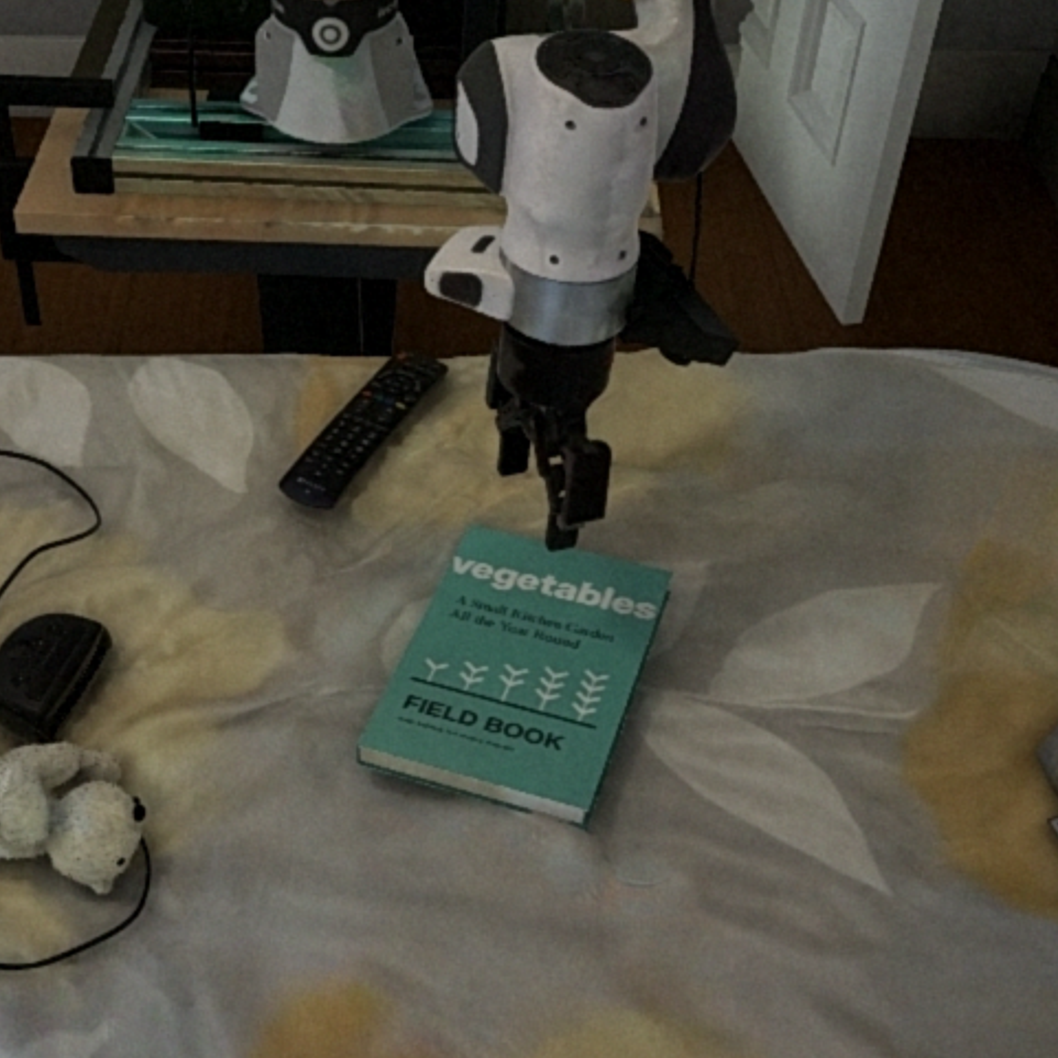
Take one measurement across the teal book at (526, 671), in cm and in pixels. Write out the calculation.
Real span ≈ 16.3 cm
Edge pixels: (413, 632), (629, 708)
Apparent span = √((629 - 413)² + (708 - 632)²) = 229 px
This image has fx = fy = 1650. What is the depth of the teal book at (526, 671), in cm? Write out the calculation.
Distance = focal length · real span / apparent span = 1650 · 16.3 / 229 = 117.4 cm
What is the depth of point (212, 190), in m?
1.60
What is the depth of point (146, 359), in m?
1.48
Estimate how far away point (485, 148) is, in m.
1.02
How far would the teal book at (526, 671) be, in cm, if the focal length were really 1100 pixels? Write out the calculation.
Distance = focal length · real span / apparent span = 1100 · 16.3 / 229 = 78.3 cm
